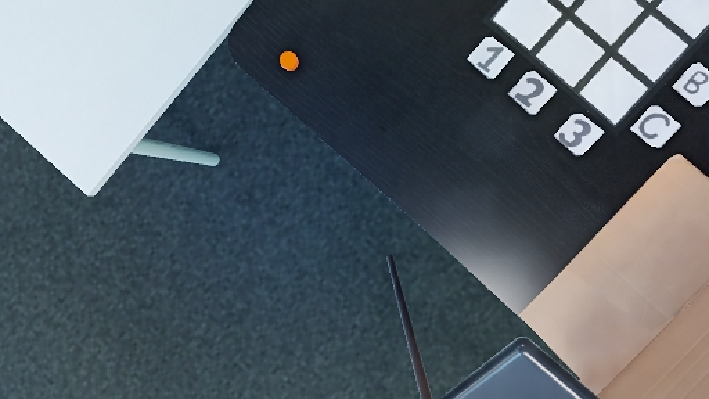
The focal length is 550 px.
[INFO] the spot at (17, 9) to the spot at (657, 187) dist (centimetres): 123
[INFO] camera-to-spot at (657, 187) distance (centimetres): 97
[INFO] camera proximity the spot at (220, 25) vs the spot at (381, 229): spot at (220, 25)
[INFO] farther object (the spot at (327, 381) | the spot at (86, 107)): spot at (327, 381)
